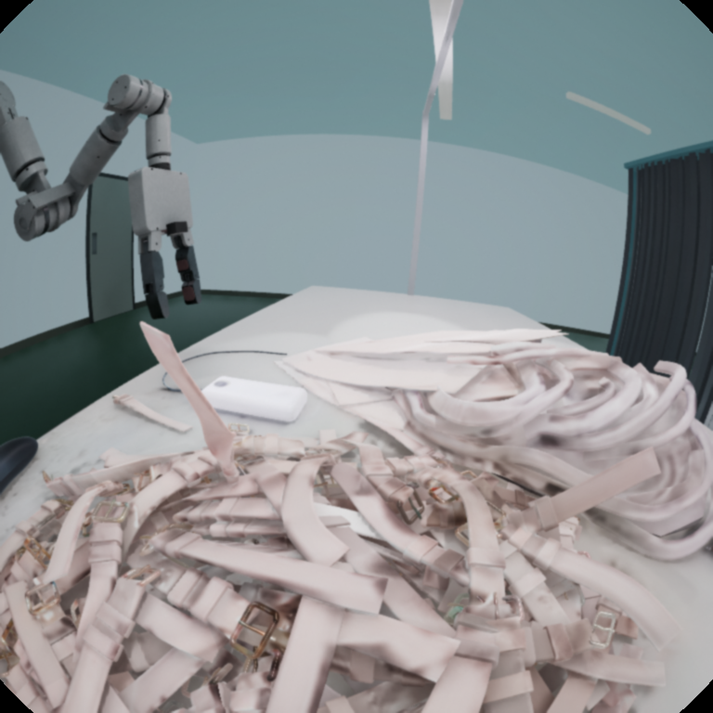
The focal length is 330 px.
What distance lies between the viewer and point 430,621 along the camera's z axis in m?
0.113

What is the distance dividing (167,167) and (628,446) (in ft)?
2.717

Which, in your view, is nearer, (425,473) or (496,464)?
(425,473)

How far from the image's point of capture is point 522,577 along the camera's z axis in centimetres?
14.9

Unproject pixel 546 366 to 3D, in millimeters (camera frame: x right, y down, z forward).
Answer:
(256, 13, 397)

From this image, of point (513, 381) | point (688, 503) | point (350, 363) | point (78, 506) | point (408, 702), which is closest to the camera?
point (408, 702)

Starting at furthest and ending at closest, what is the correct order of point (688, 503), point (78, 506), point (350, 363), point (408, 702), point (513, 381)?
point (350, 363)
point (513, 381)
point (688, 503)
point (78, 506)
point (408, 702)

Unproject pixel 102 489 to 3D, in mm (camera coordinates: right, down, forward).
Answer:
(-183, 96, 176)

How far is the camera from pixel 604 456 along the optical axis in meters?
0.254

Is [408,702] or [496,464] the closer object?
[408,702]

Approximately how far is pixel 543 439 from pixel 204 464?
0.326 metres

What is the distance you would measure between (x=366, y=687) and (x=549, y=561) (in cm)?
13.3

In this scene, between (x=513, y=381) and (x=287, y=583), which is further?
(x=513, y=381)

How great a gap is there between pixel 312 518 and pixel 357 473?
0.237 feet

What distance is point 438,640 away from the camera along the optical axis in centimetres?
9.6

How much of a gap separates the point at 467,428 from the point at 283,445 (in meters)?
0.202

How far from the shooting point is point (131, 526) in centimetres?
16.1

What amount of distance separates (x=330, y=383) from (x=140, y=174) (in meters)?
0.515

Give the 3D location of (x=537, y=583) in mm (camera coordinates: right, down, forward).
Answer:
(108, 135, 144)

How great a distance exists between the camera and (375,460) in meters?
0.254

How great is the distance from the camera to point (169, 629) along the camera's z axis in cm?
10.4

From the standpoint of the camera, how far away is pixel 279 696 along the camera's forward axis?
7.8cm

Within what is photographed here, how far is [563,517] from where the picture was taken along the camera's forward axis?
171 mm
